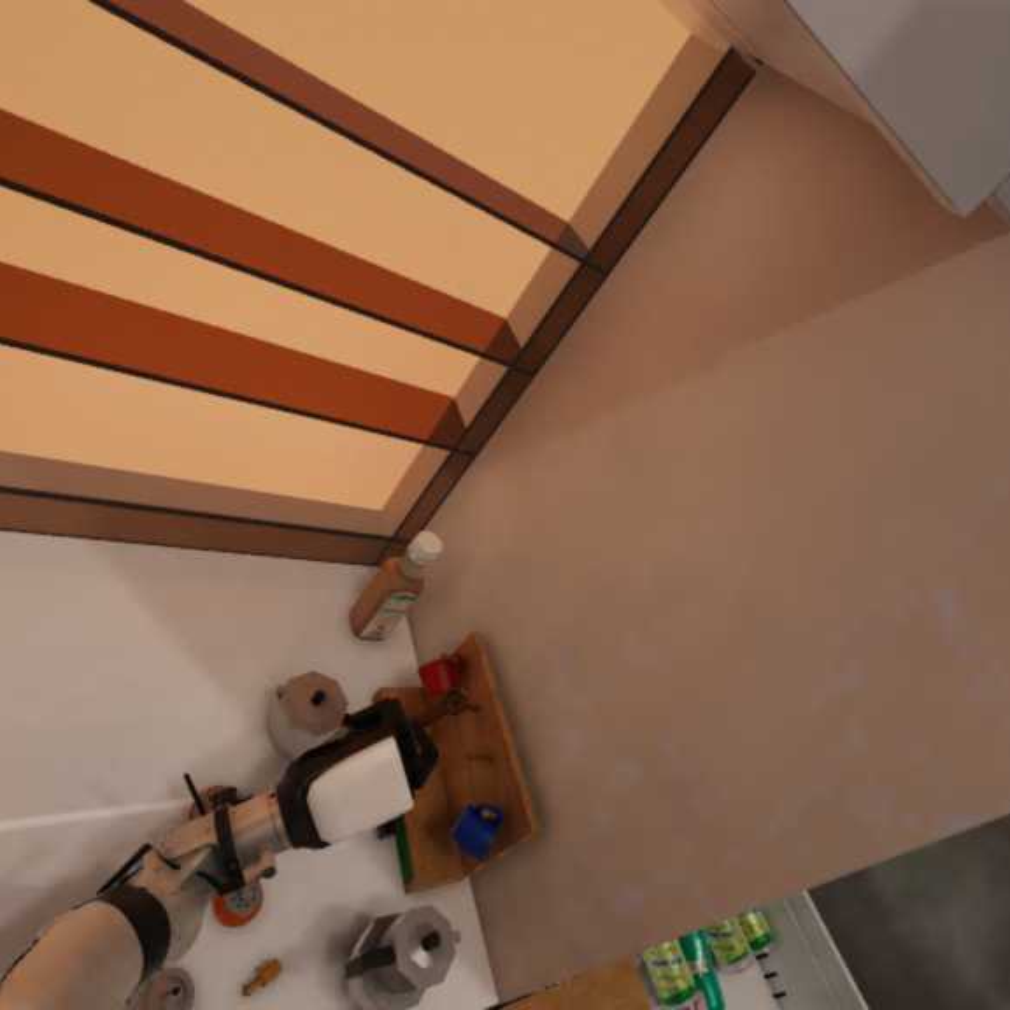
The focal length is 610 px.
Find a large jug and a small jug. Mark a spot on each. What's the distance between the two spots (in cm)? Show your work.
Large jug: at (295, 725), depth ~ 67.0 cm
Small jug: at (402, 949), depth ~ 53.7 cm
Gap in the image plane ~ 20.5 cm
Depth gap = 67.0 - 53.7 = 13.3 cm
Total distance = sqrt(gap in the image plane**2 + depth gap**2) = sqrt(20.5**2 + 13.3**2) = 24.4 cm
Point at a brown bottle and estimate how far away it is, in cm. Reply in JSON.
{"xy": [365, 614], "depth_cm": 84.5}
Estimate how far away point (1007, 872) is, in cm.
103.4
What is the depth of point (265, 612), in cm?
82.2
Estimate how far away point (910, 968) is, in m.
1.124
